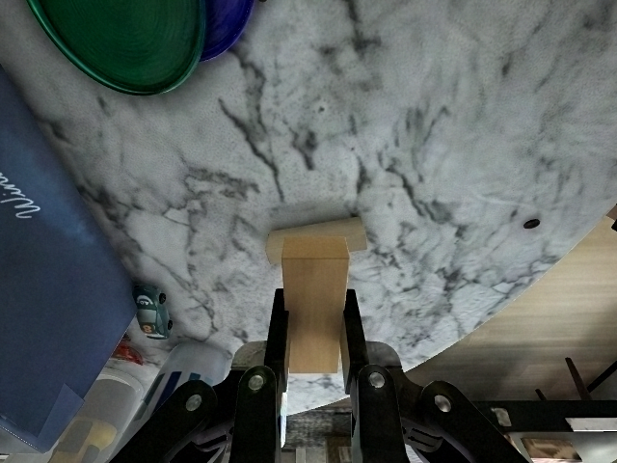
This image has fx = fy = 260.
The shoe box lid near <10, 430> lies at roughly 14 centimeters from the camera.
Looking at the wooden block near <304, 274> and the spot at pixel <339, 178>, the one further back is the spot at pixel <339, 178>.
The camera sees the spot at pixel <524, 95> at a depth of 16 centimeters.
